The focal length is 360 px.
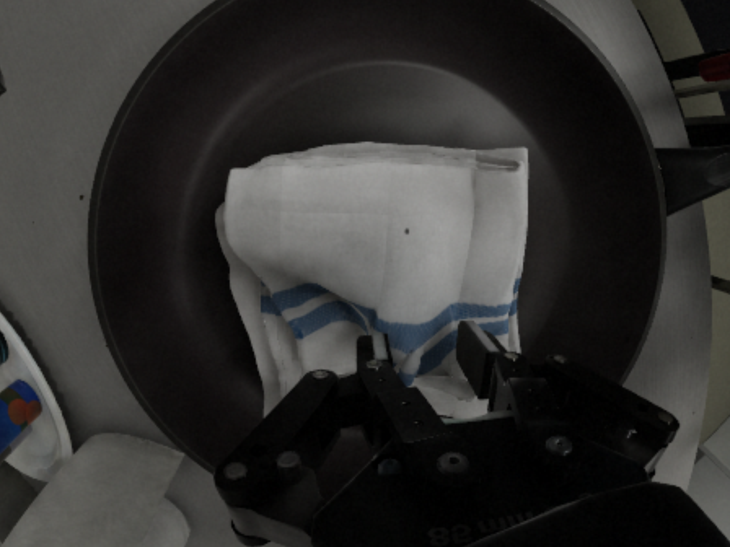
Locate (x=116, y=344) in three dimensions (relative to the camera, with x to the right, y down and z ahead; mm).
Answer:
(-127, 36, 150)

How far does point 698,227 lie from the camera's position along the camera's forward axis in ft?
0.706

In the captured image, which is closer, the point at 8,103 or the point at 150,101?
the point at 150,101

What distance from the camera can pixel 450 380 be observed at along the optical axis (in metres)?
0.148

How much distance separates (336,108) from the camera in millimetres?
179

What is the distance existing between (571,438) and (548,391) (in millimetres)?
25

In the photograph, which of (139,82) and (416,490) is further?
(139,82)

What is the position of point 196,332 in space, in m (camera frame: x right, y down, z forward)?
(-0.103, 0.036, 0.200)

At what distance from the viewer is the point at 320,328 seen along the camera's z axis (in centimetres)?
16.5

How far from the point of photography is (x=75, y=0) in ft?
0.466

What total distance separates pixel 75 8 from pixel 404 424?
0.319m

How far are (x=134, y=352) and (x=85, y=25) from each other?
22.7 centimetres

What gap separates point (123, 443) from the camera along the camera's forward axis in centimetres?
21.8

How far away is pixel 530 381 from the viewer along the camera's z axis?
0.321 feet

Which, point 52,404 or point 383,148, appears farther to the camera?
point 52,404

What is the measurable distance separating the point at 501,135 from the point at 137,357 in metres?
0.238

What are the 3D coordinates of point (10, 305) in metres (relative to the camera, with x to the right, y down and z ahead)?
(-0.298, 0.024, 0.195)

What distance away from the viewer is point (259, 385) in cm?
21.7

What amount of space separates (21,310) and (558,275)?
0.409 metres

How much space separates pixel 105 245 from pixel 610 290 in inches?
11.41

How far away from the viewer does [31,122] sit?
0.533ft

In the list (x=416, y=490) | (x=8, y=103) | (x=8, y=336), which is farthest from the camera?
(x=8, y=336)

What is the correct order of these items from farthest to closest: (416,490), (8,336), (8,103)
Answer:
1. (8,336)
2. (8,103)
3. (416,490)
